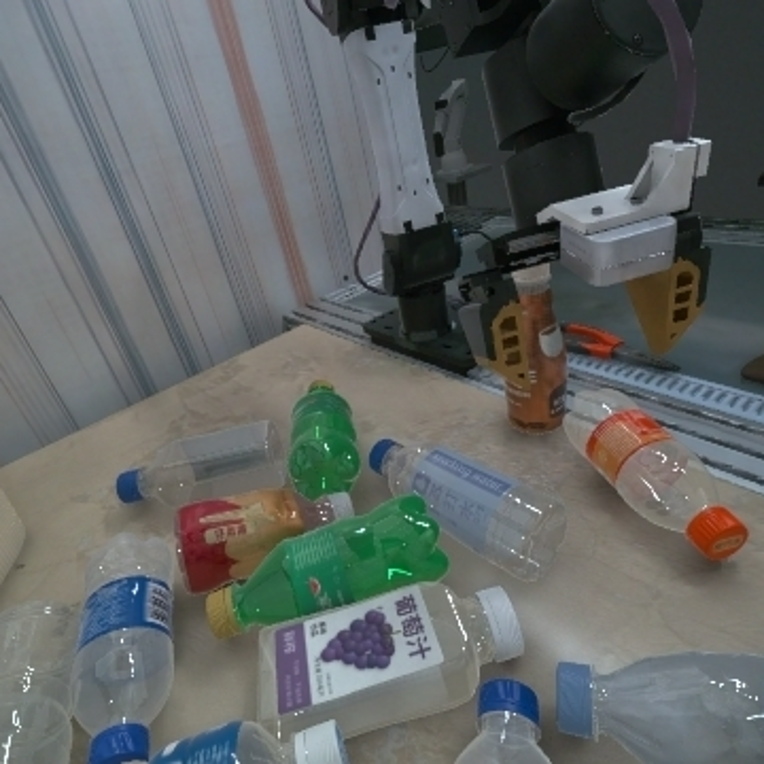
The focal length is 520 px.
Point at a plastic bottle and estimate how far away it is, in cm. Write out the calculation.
Position in the image: (302, 678)
Endpoints: (257, 696), (498, 627)
Size in pixels = sqrt((498 - 257)^2 + (696 - 627)^2) = 251 px
Real size: about 13.8 cm
Depth = focal length * real size / size in pixels = 520 * 13.8 / 251 = 28.6 cm
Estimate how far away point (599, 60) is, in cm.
24.0
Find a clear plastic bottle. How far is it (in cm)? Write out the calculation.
Position in the image: (631, 436)
Endpoints: (577, 394), (702, 519)
Size in pixels = sqrt((702 - 577)^2 + (519 - 394)^2) = 177 px
Real size: about 13.6 cm
Depth = focal length * real size / size in pixels = 520 * 13.6 / 177 = 40.0 cm
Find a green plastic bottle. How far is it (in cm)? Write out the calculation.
Position in the image: (376, 557)
Endpoints: (225, 590), (441, 532)
Size in pixels = sqrt((441 - 225)^2 + (590 - 532)^2) = 224 px
Real size: about 14.7 cm
Depth = focal length * real size / size in pixels = 520 * 14.7 / 224 = 34.1 cm
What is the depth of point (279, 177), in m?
0.83
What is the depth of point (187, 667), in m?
0.35
